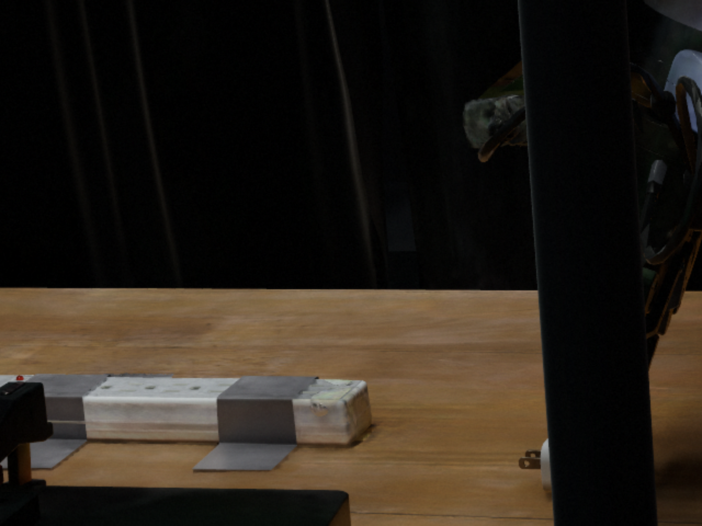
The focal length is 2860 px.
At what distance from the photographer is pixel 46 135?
2111mm

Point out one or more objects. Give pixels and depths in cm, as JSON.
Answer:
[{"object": "duct tape", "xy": [241, 410], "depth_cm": 163.2}]

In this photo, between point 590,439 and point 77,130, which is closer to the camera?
point 590,439

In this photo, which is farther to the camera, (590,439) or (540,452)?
(540,452)

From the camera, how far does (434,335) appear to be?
6.026ft

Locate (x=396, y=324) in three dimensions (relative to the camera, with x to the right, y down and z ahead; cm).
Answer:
(3.0, 4.1, 187.2)

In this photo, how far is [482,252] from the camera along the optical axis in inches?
76.76

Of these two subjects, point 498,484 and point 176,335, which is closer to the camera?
point 498,484

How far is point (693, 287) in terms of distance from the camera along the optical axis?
1.94 m

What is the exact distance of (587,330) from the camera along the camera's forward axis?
85.2 cm

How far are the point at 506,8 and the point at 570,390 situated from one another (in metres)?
1.08

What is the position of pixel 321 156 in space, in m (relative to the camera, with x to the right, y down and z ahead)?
(-0.020, -0.075, 1.995)

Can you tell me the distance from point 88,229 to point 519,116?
850 millimetres

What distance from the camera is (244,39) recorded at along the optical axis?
6.524 ft

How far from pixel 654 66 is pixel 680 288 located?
0.461 ft

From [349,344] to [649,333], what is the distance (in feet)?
1.36

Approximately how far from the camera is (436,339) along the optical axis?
6.000 ft

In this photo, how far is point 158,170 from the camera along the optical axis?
2.02 metres
